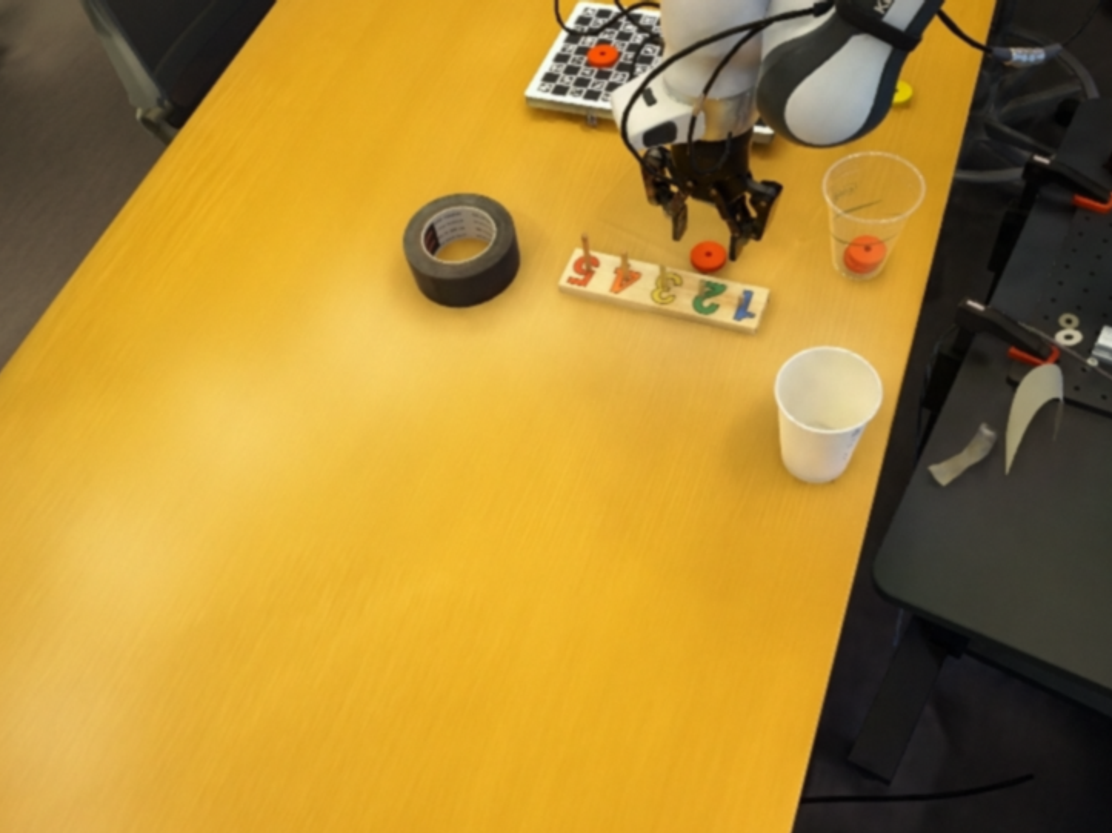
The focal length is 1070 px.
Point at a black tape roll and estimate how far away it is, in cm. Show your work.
Pixel: (434, 231)
Edges: (409, 267), (516, 232)
Size in pixels = sqrt((516 - 409)**2 + (267 - 232)**2) = 113 px
True size ~ 11.8 cm
Distance from the camera = focal length * true size / size in pixels = 1070 * 11.8 / 113 = 111.7 cm
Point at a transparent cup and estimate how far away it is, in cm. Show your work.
Pixel: (868, 229)
Edges: (832, 257), (893, 154)
Size in pixels = sqrt((893 - 832)**2 + (257 - 154)**2) = 120 px
True size ~ 11.4 cm
Distance from the camera = focal length * true size / size in pixels = 1070 * 11.4 / 120 = 101.7 cm
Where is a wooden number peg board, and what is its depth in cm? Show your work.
Pixel: (597, 274)
Edges: (569, 261), (761, 320)
Size in pixels = sqrt((761 - 569)**2 + (320 - 261)**2) = 201 px
True size ~ 21.4 cm
Distance from the camera = focal length * true size / size in pixels = 1070 * 21.4 / 201 = 113.9 cm
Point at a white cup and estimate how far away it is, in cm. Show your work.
Pixel: (826, 388)
Edges: (786, 465), (850, 351)
Size in pixels = sqrt((850 - 786)**2 + (465 - 351)**2) = 131 px
True size ~ 12.0 cm
Distance from the camera = focal length * true size / size in pixels = 1070 * 12.0 / 131 = 98.0 cm
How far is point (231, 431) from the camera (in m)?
1.077
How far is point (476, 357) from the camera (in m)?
1.094
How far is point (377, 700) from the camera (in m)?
0.910
